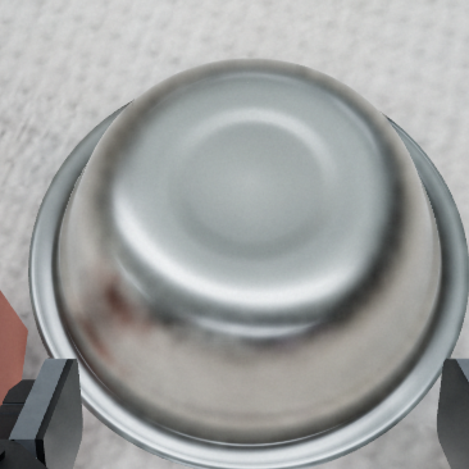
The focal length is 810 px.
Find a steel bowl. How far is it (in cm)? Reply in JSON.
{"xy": [264, 319], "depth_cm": 19.4}
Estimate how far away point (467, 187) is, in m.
0.26
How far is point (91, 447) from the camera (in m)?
0.23
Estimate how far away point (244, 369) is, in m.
0.20
